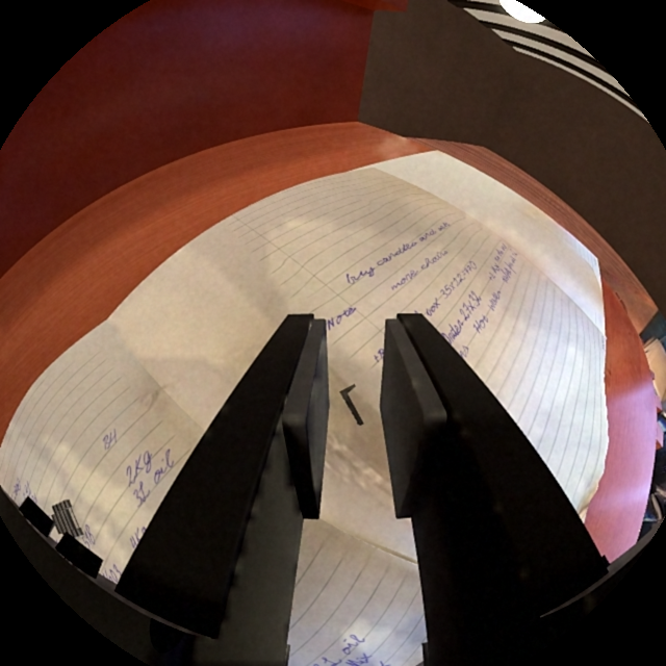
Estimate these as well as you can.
please estimate depth for the surface at (357, 256)
In cm, please. Round it. 11 centimeters
If I'm looking through this camera, how far away is the surface at (392, 458) (cm)? Round it. 5 centimeters
Could you estimate how far the surface at (269, 303) is from the camera (cm)? Round it. 9 centimeters
i need the depth for the surface at (163, 362)
In cm, please. Round it. 8 centimeters
Is the surface at (316, 504) further away from the camera than the surface at (517, 326)? no
